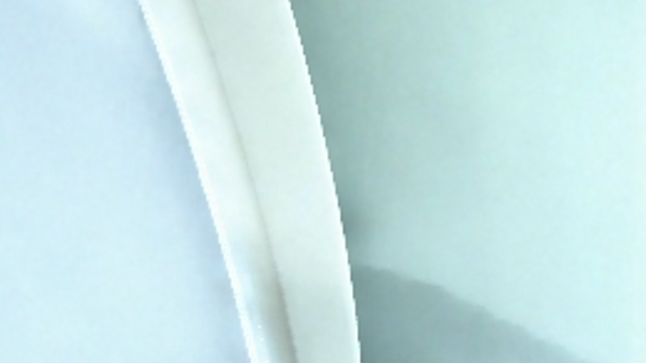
**Camera-to-spot at <634, 304> range, in millimetres?**
108 millimeters

**I want to know how far the spot at <642, 63> is from the camera. Report lengths in millimetres.**
95 millimeters

**Camera distance of the spot at <368, 125>, in millimetres?**
112 millimeters

**how far away is the spot at <570, 267> from the camera in this shot
Report lengths in millimetres.**
109 millimeters

**Let me check the distance from the spot at <642, 63> to the spot at <590, 133>. Report lengths in millimetres.**
8 millimeters

